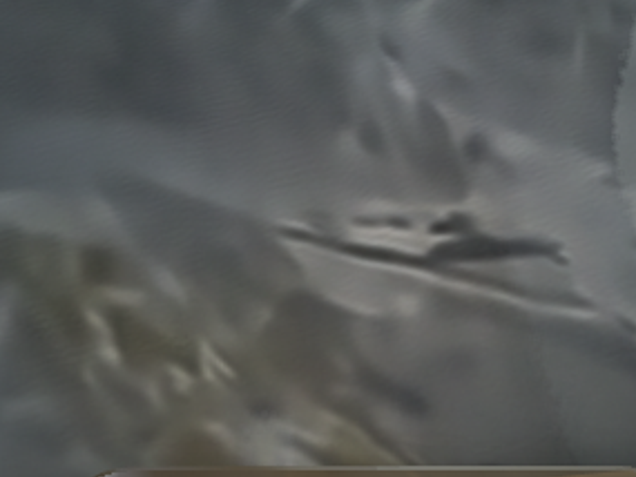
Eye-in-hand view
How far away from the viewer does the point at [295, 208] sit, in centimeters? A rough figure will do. I'd say 29 cm.
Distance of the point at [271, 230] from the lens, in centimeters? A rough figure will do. 29 cm from the camera.
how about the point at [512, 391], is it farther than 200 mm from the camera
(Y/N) Y.
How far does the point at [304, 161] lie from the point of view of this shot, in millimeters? Roughly 300 mm.
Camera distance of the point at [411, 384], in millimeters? That's 268 mm.
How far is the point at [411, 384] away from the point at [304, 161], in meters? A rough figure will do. It comes to 0.06 m.
